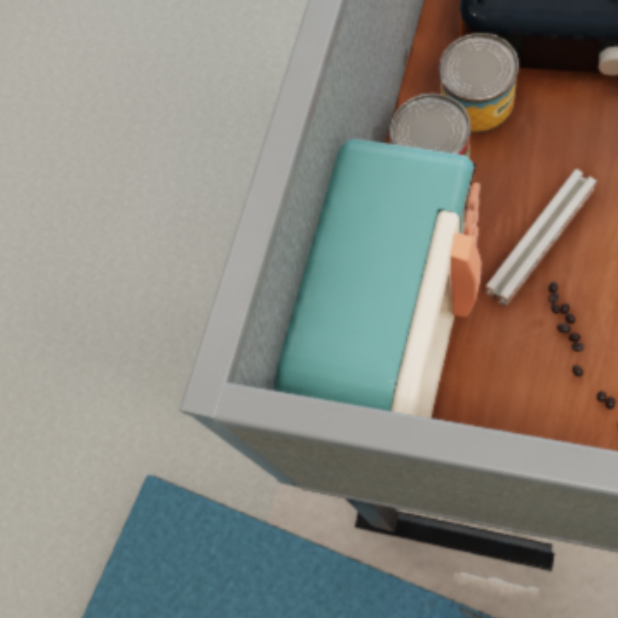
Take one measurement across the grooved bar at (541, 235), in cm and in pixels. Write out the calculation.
Physical size ≈ 13.4 cm
Opposite edges: (494, 298), (585, 179)
Size in the image = √((585 − 494)² + (298 − 179)²) = 150 px
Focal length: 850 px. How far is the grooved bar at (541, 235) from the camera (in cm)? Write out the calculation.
Depth = focal length × physical size ÷ size in the image = 850 × 13.4 ÷ 150 = 75.9 cm
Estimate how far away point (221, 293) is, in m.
0.515
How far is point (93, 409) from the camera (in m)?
1.545
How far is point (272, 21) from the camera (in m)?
1.744
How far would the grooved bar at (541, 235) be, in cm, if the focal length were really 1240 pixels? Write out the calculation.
Depth = focal length × physical size ÷ size in the image = 1240 × 13.4 ÷ 150 = 110.8 cm
